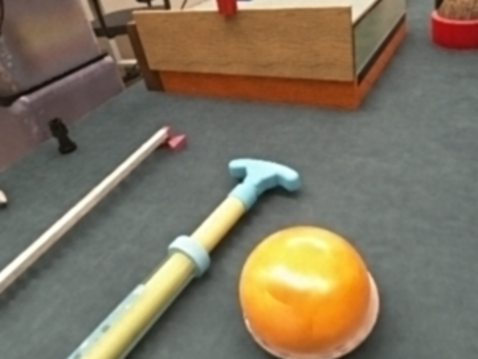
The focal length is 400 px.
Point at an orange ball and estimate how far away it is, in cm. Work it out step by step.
Position in the image: (306, 270)
Edges: (259, 245), (350, 336)
Apparent size = sqrt((350 - 259)^2 + (336 - 245)^2) = 129 px
Actual size ≈ 6.9 cm
Distance from the camera = focal length * actual size / apparent size = 400 * 6.9 / 129 = 21.4 cm
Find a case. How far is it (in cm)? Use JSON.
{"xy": [270, 35], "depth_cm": 48.3}
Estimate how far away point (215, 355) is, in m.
0.24
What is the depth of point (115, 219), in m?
0.37
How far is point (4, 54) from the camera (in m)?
0.61
